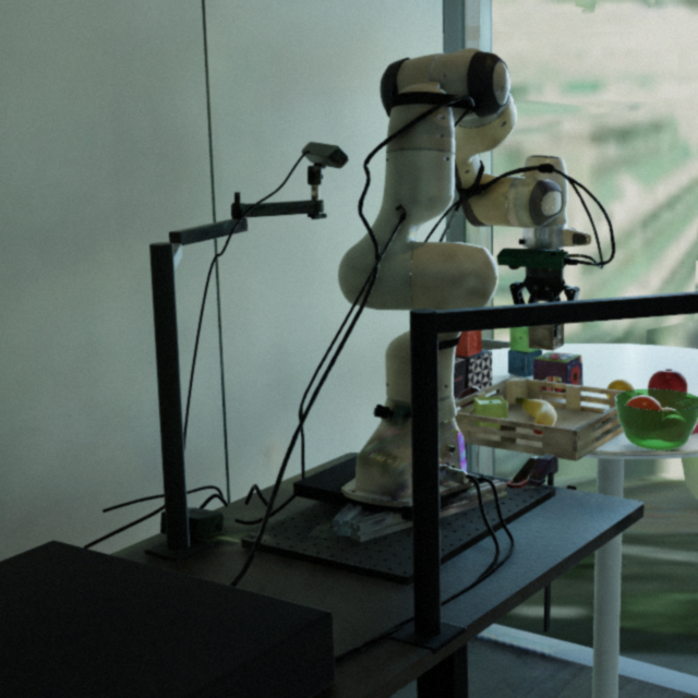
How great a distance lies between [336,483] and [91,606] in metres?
0.629

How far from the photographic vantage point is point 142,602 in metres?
1.541

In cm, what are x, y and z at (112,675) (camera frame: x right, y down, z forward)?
(-24.9, 34.4, 135.2)

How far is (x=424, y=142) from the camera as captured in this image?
1990 mm

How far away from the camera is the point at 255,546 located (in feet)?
5.785

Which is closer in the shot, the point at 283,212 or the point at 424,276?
the point at 424,276

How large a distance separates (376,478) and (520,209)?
660 millimetres

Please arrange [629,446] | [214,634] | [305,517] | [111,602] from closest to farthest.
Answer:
1. [214,634]
2. [111,602]
3. [305,517]
4. [629,446]

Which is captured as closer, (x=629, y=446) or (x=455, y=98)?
(x=455, y=98)

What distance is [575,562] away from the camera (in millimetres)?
1897

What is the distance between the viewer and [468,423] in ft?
7.630

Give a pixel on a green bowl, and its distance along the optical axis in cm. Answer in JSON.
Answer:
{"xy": [668, 426], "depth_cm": 221.0}

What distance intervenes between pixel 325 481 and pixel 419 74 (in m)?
0.678

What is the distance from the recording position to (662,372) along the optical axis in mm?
2515

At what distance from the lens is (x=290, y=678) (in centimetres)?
143.8

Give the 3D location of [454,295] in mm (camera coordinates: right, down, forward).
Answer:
(163, -83, 1984)

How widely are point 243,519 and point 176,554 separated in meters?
0.193

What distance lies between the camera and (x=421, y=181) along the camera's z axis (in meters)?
1.990
